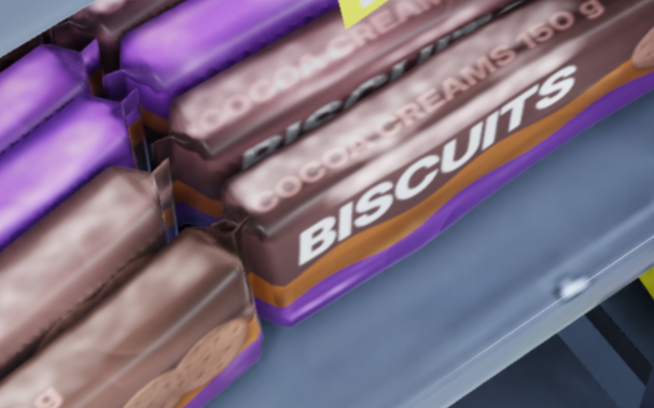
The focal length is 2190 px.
- the cocoa biscuit pack seen at <426, 131> depth from viewpoint: 29.5 inches
- the spot at <142, 26> camera range: 30.0 inches
- the spot at <377, 303> distance to camera: 31.0 inches
- the spot at <324, 176> camera depth: 29.1 inches
